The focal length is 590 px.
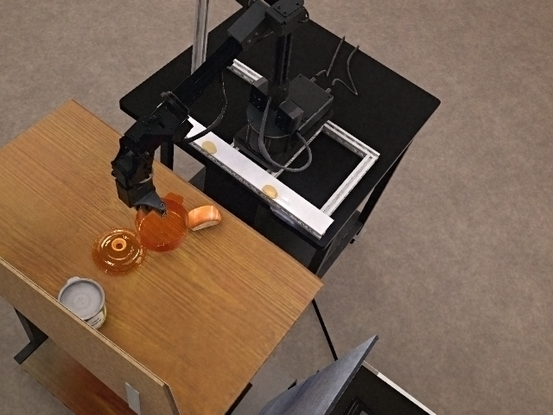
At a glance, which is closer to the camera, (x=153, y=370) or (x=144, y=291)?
(x=153, y=370)

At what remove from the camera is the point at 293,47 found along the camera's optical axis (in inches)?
54.26

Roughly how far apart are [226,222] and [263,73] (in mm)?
422

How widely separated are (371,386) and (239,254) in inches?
11.95

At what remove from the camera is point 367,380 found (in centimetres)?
92.3

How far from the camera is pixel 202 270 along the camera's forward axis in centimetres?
99.4

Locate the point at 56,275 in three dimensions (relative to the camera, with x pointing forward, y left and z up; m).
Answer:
(0.946, 0.350, -0.108)

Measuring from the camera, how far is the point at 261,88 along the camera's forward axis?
3.484 feet

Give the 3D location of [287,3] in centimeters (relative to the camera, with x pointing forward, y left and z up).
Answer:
(80.2, -1.5, 27.6)

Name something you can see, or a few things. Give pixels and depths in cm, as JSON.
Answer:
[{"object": "clear orange cover", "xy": [116, 258], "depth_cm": 96.1}]

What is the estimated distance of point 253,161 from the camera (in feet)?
3.881

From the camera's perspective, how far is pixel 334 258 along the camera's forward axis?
67.17 inches

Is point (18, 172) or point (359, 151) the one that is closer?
point (18, 172)

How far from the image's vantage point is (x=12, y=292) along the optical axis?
0.852 metres

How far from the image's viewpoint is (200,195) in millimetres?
1071

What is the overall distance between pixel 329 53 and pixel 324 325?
2.577 ft

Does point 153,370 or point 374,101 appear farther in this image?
point 374,101

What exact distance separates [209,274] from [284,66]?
1.203 feet
